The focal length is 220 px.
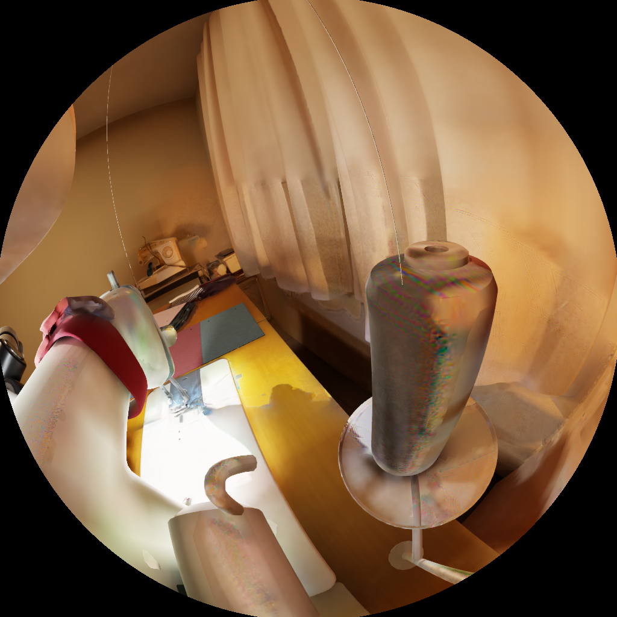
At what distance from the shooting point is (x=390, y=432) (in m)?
0.08

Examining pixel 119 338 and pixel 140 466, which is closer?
pixel 119 338

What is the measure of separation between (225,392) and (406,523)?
0.27 m

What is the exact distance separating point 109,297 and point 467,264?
25.0 centimetres

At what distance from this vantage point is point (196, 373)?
330mm

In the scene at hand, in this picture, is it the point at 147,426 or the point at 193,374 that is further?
the point at 193,374

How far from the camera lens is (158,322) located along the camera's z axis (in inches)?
21.39

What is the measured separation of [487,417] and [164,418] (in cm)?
38.6

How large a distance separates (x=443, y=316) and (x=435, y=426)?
49 millimetres

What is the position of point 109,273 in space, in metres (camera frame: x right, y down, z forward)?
(-0.215, -0.038, 0.161)

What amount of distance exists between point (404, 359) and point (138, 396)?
0.548 feet

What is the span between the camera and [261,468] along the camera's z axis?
171mm

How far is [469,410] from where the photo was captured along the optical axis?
0.12 meters

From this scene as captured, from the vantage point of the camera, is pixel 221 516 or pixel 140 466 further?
pixel 140 466

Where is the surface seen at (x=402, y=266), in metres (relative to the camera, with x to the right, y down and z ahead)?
(0.027, -0.012, 0.057)

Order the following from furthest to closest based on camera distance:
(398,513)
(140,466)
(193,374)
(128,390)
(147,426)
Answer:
(193,374) → (147,426) → (140,466) → (128,390) → (398,513)

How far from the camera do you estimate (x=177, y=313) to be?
1.851 feet

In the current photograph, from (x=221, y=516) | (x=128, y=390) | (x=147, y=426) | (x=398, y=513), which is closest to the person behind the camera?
(x=221, y=516)

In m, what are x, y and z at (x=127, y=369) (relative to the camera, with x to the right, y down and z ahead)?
(-0.127, 0.043, 0.109)

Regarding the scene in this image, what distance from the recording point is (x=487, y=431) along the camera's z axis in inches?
3.86

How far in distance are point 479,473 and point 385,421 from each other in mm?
98

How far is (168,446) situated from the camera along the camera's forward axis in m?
0.20

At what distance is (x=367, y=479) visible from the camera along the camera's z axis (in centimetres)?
10.5
